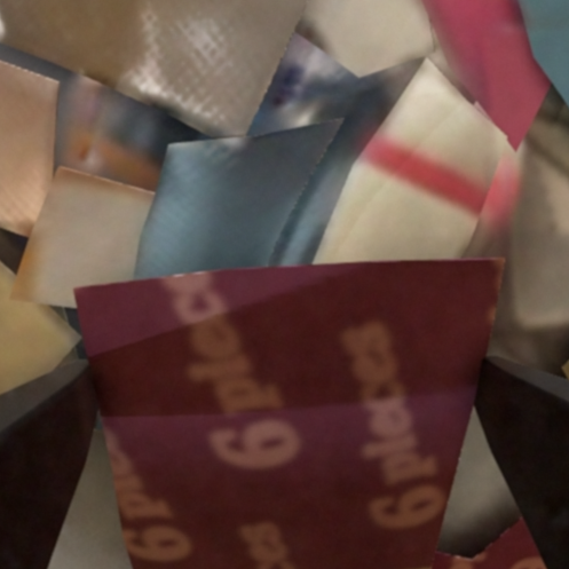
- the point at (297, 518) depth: 0.118m
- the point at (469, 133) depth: 0.141m
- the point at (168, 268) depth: 0.146m
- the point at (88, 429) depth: 0.098m
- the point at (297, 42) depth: 0.136m
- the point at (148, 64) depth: 0.123m
